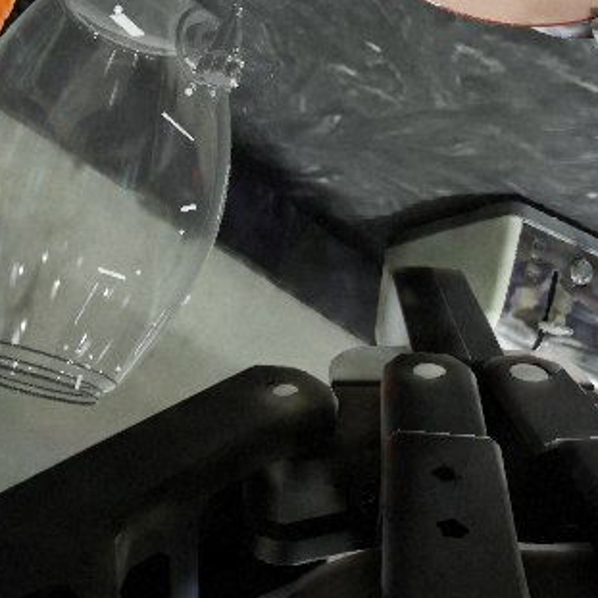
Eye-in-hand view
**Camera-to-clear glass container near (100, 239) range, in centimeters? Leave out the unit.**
76.1

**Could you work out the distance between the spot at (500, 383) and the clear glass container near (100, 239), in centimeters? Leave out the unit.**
66.2

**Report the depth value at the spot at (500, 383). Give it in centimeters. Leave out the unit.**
12.5

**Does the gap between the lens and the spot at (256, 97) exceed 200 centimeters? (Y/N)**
N

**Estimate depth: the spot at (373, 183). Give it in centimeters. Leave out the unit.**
118.6

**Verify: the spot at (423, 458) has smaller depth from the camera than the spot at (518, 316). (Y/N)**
Y

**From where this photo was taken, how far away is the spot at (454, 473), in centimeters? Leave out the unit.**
9.9

